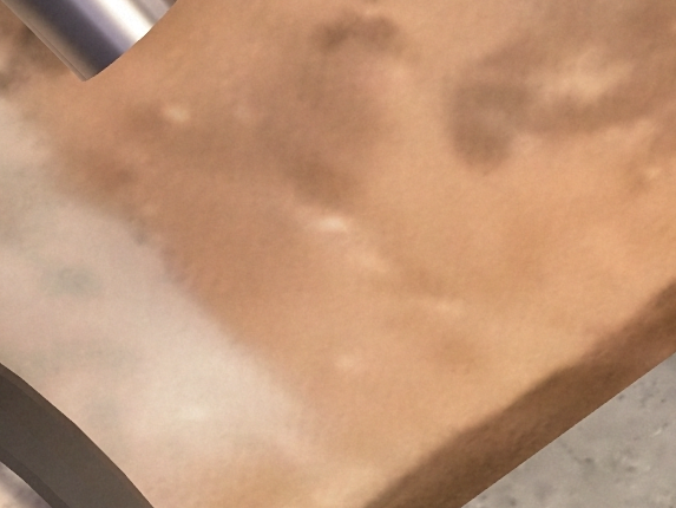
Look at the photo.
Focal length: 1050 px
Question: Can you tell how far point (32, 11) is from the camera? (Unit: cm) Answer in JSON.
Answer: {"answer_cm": 13.0}

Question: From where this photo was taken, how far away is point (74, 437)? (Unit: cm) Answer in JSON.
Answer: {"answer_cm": 14.9}

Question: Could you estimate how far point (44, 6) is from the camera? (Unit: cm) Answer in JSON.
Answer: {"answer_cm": 12.9}

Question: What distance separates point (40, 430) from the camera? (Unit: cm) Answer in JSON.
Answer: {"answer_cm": 14.6}

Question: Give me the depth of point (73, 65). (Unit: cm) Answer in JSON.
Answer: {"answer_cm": 13.5}

